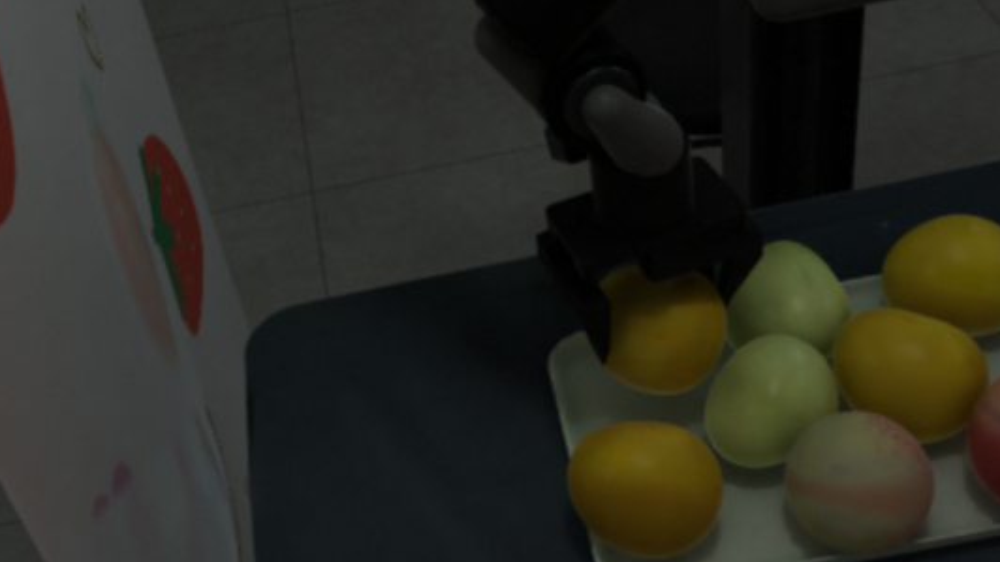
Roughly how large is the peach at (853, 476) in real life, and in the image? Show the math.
Actual span ≈ 7.9 cm
Opposite edges: (806, 429), (911, 534)
Span in pixels = √((911 − 806)² + (534 − 429)²) = 148 px
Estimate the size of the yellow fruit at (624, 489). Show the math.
Actual span ≈ 8.7 cm
Opposite edges: (567, 489), (723, 489)
Span in pixels = 723 − 567 = 156 px
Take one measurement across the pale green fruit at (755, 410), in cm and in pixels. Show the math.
Actual span ≈ 8.4 cm
Opposite edges: (714, 449), (819, 351)
Span in pixels = √((819 − 714)² + (449 − 351)²) = 144 px
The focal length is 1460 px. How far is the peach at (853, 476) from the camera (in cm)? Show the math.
Distance from the camera = focal length × actual span ÷ span in pixels = 1460 × 7.9 ÷ 148 = 77.9 cm
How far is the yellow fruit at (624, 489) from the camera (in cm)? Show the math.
Distance from the camera = focal length × actual span ÷ span in pixels = 1460 × 8.7 ÷ 156 = 81.4 cm
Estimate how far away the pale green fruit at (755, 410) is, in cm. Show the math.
Distance from the camera = focal length × actual span ÷ span in pixels = 1460 × 8.4 ÷ 144 = 85.2 cm
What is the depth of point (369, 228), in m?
2.316
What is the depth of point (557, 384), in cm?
94.4
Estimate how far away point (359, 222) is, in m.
2.330
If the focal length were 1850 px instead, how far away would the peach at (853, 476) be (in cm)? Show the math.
Distance from the camera = focal length × actual span ÷ span in pixels = 1850 × 7.9 ÷ 148 = 98.8 cm
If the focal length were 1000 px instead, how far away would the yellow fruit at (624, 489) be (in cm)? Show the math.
Distance from the camera = focal length × actual span ÷ span in pixels = 1000 × 8.7 ÷ 156 = 55.8 cm
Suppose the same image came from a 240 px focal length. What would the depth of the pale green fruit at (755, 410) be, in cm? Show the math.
Distance from the camera = focal length × actual span ÷ span in pixels = 240 × 8.4 ÷ 144 = 14.0 cm
